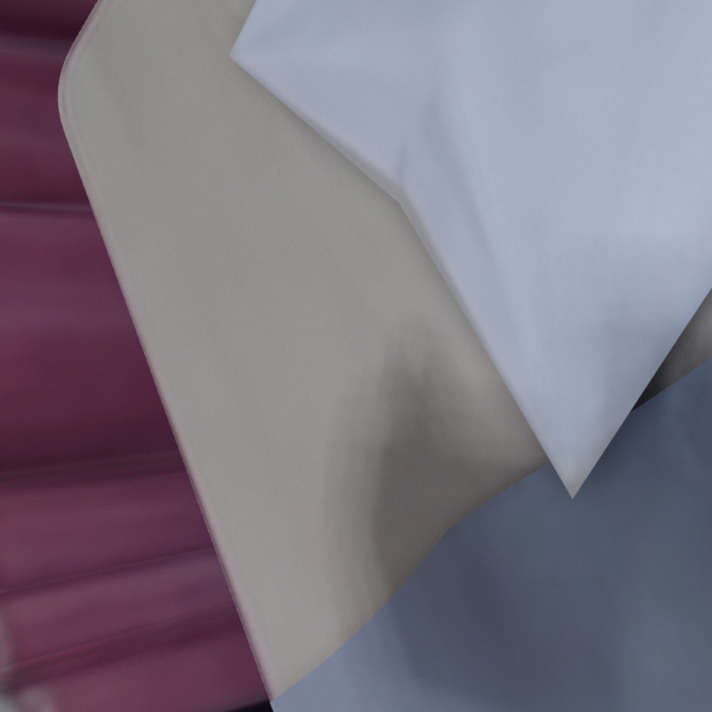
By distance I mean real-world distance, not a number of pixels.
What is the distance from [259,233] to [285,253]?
0.015 metres

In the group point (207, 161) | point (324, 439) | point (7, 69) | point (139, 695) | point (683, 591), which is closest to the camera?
point (683, 591)

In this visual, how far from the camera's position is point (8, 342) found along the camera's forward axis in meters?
0.545

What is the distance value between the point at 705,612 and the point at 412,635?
0.094 meters

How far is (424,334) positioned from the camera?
0.981 ft

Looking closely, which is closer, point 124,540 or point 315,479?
point 315,479

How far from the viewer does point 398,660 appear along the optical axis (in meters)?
0.305

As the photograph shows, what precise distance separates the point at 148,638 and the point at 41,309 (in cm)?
19.4

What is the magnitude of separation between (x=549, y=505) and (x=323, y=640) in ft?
0.340

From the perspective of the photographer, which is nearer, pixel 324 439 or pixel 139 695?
pixel 324 439

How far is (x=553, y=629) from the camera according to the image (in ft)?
0.870

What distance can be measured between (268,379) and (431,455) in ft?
0.250

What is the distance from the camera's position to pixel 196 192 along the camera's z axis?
14.88 inches

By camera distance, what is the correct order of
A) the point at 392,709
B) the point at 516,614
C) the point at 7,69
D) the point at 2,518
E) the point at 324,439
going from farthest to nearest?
the point at 7,69
the point at 2,518
the point at 324,439
the point at 392,709
the point at 516,614

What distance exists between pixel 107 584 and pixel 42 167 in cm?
33.3

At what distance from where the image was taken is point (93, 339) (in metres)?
0.584

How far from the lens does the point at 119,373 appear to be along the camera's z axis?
594 mm

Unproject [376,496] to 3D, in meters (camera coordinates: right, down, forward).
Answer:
(0.006, 0.043, 0.314)

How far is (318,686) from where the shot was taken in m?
0.330

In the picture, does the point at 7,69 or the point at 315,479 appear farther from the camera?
the point at 7,69

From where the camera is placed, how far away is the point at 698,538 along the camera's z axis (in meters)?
0.236

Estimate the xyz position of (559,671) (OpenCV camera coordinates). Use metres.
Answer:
(0.052, 0.080, 0.264)

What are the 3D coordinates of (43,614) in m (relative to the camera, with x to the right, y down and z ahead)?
(-0.137, 0.114, 0.458)
